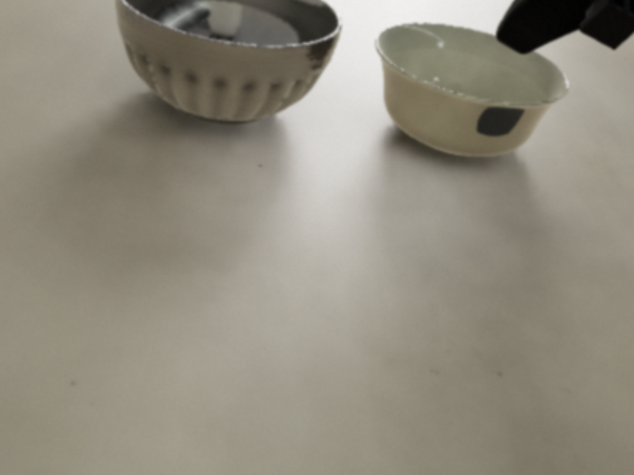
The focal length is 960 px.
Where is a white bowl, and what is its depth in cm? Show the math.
Pixel: (449, 104)
Edge pixels: (382, 73), (548, 110)
Apparent size = sqrt((548 - 382)^2 + (110 - 73)^2) = 170 px
Real size ≈ 10.6 cm
Distance from the camera = focal length * real size / apparent size = 960 * 10.6 / 170 = 59.9 cm
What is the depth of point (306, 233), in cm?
50.4
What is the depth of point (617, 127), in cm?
71.4
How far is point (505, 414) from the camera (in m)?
0.411
